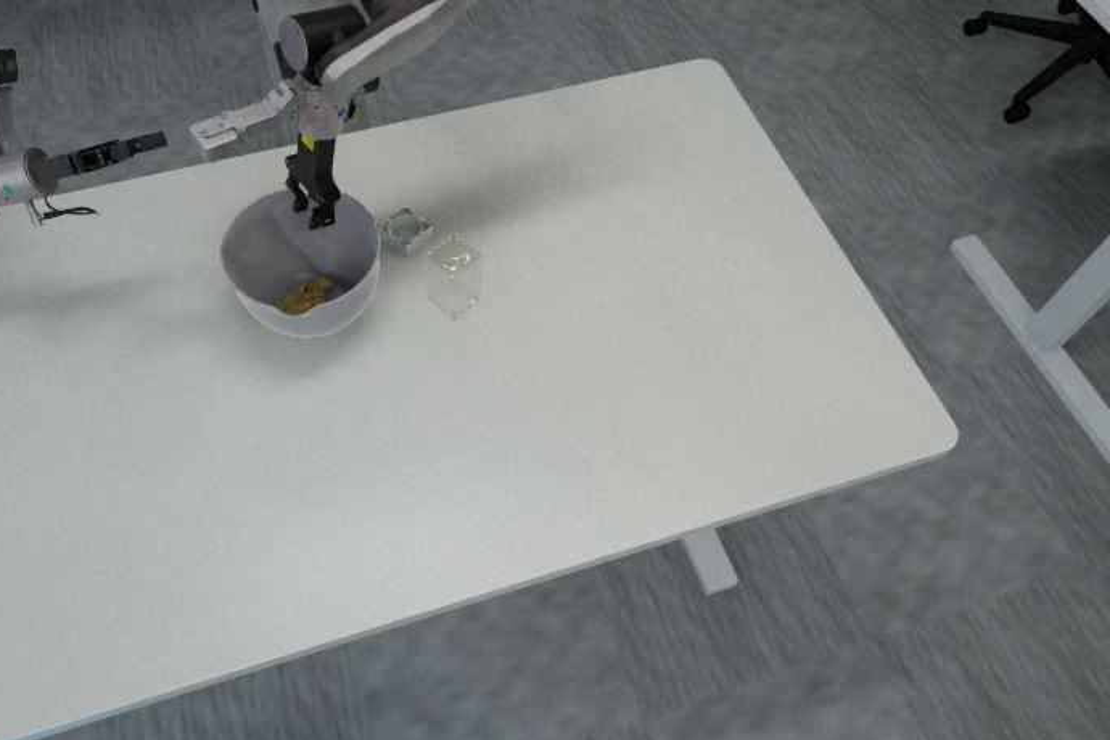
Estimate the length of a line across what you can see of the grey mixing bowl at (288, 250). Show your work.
True size ≈ 20.9 cm
Opposite edges: (220, 258), (379, 268)
Size in pixels = √((379 - 220)² + (268 - 258)²) = 159 px
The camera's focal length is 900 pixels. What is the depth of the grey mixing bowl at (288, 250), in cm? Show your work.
Depth = focal length × true size / size in pixels = 900 × 20.9 / 159 = 118.3 cm
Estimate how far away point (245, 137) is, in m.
0.998
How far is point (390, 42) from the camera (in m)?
0.954
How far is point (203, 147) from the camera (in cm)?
97.4
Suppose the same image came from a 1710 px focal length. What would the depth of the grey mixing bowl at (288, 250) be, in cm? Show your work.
Depth = focal length × true size / size in pixels = 1710 × 20.9 / 159 = 224.8 cm
